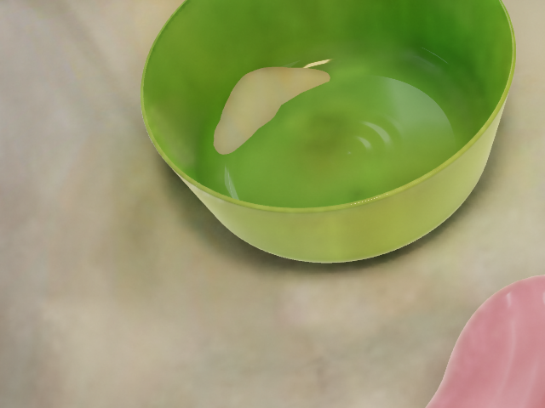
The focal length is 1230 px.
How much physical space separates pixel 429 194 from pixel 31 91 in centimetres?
16.5

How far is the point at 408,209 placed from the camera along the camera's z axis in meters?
0.366

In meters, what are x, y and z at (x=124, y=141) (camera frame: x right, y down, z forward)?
(-0.052, -0.022, 0.429)

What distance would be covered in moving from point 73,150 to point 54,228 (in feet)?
0.117

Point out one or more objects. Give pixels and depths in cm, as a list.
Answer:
- green bowl (412, 107): 43.4 cm

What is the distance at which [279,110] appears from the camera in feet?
1.459

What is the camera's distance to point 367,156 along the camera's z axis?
42.4 cm

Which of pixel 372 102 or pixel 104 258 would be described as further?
pixel 372 102

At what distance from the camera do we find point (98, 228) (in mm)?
403

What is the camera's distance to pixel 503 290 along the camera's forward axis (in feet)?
1.074

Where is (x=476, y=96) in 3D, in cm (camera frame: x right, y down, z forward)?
(7.0, -3.7, 42.4)

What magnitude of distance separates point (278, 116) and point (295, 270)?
67 mm

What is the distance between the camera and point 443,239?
15.56 inches

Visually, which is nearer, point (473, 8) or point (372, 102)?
point (473, 8)

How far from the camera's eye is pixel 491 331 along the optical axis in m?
0.312

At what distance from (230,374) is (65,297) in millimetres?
60

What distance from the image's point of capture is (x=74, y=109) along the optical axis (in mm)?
442

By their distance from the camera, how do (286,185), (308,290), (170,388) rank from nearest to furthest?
(170,388), (308,290), (286,185)
